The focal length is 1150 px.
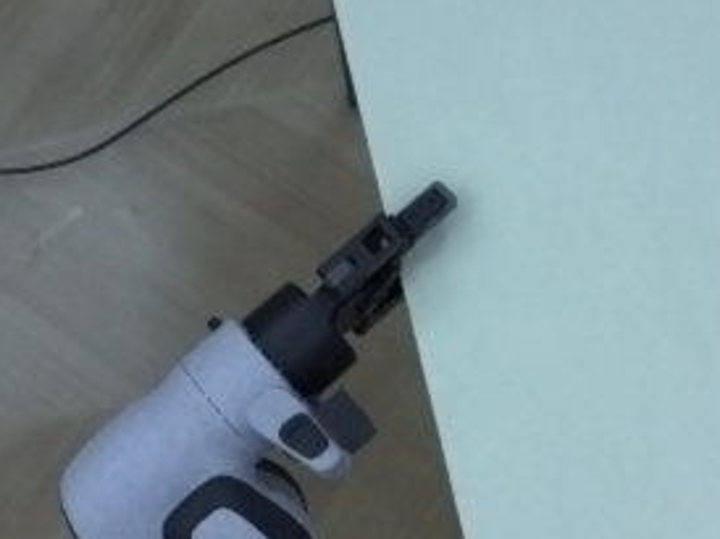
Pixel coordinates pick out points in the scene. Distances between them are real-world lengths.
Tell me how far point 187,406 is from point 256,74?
3.224 feet

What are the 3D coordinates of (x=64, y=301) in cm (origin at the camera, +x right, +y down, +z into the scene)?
(-41.4, 4.4, 159.5)

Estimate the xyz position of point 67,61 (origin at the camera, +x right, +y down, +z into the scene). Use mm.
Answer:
(-435, -308, 1691)

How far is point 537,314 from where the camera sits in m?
0.78

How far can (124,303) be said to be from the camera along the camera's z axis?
5.214 ft

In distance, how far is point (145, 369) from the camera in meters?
1.56

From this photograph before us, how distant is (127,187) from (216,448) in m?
0.94

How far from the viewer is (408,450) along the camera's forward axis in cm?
151.5

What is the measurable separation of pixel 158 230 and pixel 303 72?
309mm

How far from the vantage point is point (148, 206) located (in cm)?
162.4

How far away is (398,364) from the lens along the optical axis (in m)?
1.55

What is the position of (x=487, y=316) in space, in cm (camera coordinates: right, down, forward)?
(8.5, 3.2, 78.5)

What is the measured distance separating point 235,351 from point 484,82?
262 millimetres

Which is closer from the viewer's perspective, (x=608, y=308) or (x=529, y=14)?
(x=608, y=308)

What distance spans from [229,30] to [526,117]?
952 mm

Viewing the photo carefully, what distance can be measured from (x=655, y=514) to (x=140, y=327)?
97.0 centimetres

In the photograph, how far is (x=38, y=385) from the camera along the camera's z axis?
156.6 centimetres

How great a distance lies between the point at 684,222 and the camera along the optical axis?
0.79 m

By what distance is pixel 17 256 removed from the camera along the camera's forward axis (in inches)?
63.64
